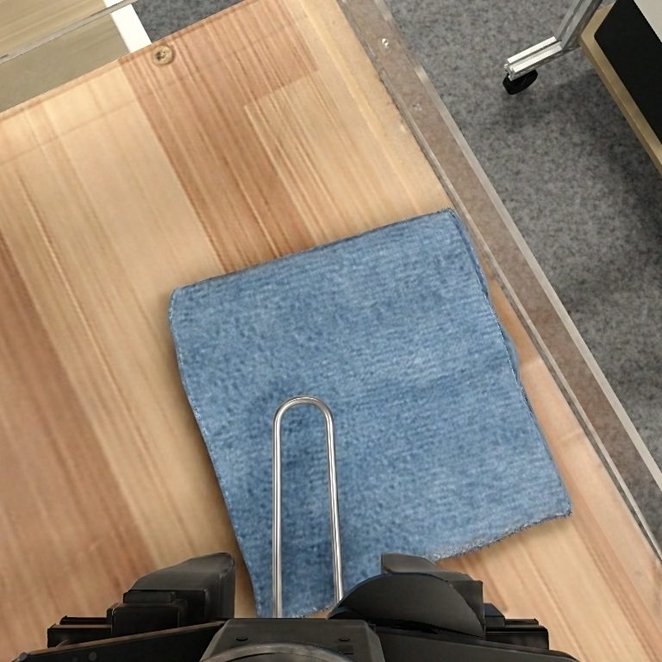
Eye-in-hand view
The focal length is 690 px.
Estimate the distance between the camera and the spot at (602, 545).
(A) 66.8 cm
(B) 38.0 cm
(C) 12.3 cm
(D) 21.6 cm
(D) 21.6 cm
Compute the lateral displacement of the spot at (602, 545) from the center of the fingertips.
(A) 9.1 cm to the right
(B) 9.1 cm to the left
(A) 9.1 cm to the right
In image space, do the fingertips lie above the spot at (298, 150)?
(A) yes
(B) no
(B) no
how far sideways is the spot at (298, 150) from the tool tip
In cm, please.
0.5 cm to the left
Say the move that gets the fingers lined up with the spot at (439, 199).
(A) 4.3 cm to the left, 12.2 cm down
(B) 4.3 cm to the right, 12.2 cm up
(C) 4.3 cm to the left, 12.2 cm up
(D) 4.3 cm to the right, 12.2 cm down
(B) 4.3 cm to the right, 12.2 cm up
